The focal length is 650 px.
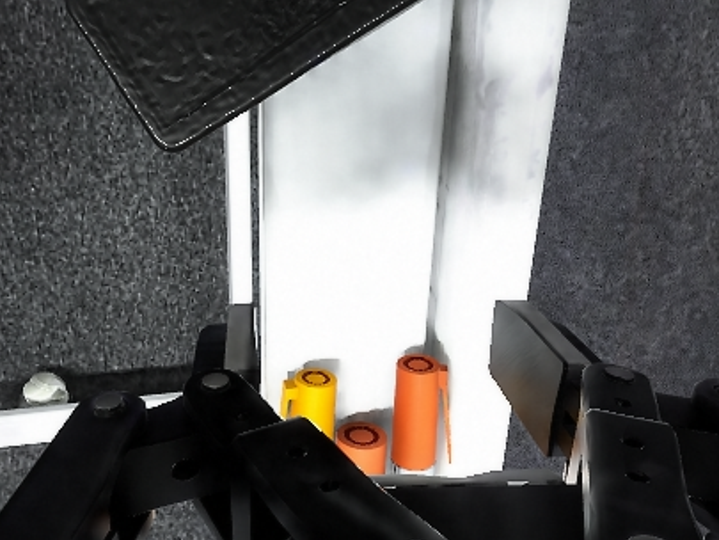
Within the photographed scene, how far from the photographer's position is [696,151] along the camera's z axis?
1243mm

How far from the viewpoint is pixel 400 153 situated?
225mm

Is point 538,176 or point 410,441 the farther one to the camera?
point 410,441

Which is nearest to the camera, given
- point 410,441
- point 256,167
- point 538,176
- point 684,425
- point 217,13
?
point 684,425

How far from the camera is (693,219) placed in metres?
1.291

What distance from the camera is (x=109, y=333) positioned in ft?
3.275

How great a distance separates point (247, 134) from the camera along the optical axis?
0.811 meters

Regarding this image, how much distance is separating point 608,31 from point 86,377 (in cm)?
101.8

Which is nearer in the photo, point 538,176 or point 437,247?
point 538,176

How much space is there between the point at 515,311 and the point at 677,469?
0.219ft

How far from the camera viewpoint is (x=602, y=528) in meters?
0.077

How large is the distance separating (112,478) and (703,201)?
1.377 metres

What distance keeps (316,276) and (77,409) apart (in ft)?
0.428

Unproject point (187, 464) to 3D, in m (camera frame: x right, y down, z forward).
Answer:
(-0.032, 0.036, 0.115)

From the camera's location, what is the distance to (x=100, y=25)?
16.1 centimetres

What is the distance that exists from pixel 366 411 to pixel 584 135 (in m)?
1.020

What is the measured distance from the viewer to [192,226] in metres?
0.989

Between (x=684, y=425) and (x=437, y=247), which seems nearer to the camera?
(x=684, y=425)

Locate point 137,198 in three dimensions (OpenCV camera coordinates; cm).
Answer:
(-33.5, -10.9, 94.8)

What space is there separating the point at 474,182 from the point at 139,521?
155 mm

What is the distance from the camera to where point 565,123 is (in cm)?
114.0

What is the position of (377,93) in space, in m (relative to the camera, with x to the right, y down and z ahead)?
(0.005, -0.058, 0.216)

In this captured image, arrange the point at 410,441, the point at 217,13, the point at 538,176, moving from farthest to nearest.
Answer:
the point at 410,441, the point at 538,176, the point at 217,13
